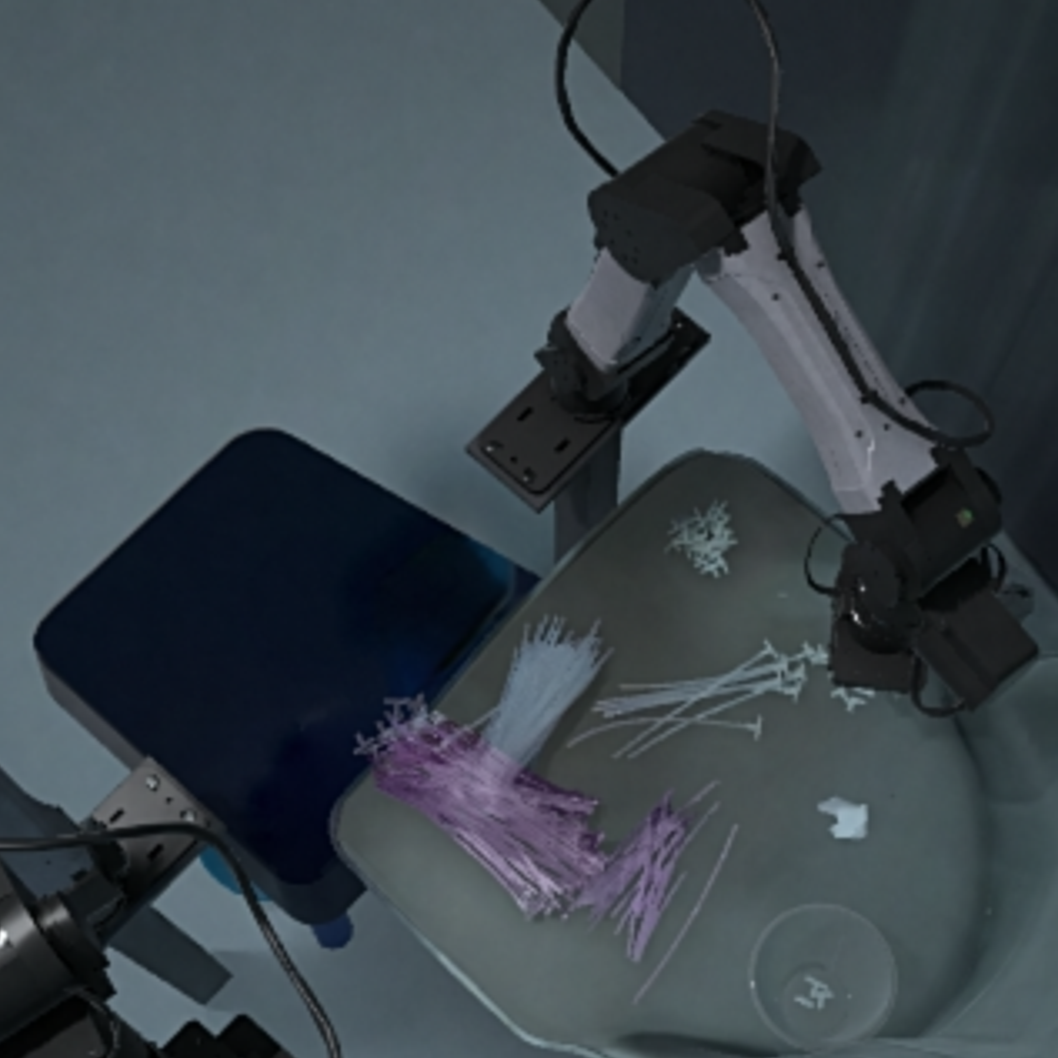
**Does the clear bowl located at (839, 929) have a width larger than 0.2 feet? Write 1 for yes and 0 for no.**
1

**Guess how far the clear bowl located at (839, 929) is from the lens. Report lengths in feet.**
4.3 feet.

